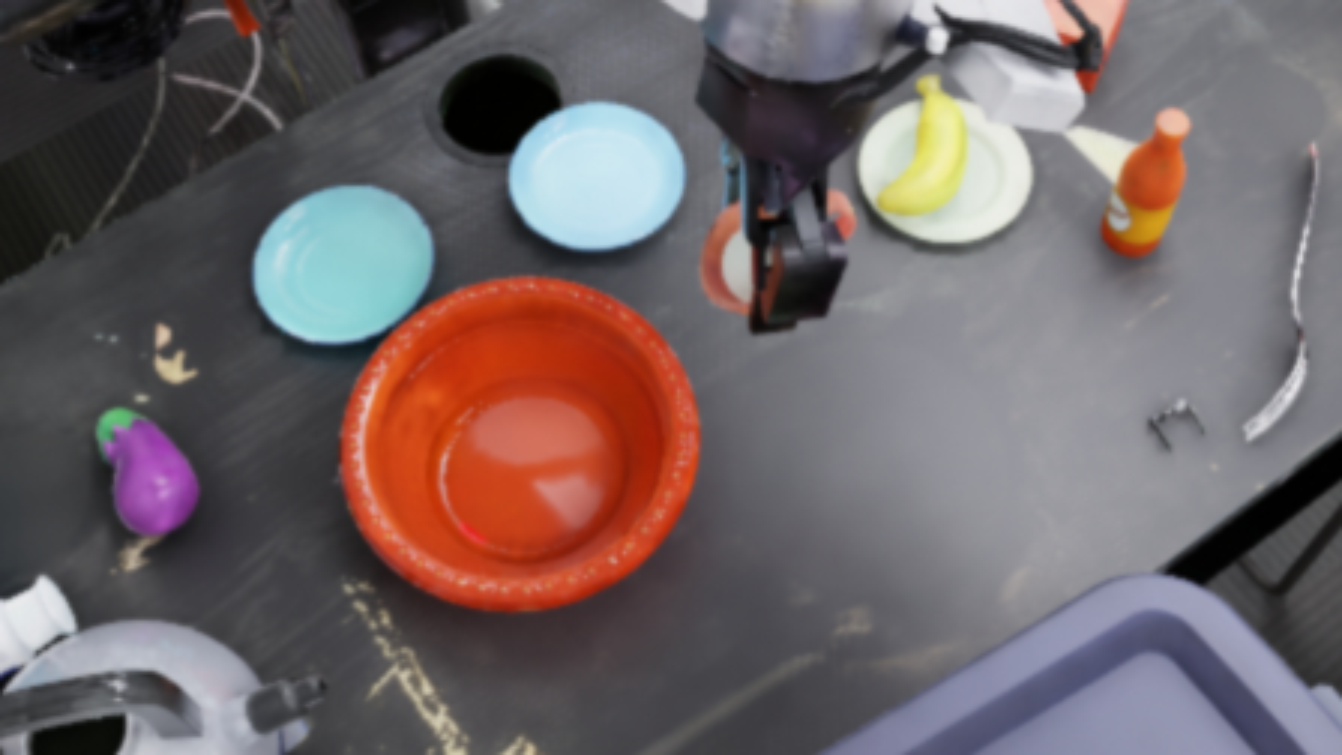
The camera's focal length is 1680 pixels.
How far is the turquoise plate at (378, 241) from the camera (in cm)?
91.8
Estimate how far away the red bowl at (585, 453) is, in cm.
82.4
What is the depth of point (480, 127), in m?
1.08
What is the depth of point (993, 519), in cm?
85.2
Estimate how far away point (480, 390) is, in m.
0.89
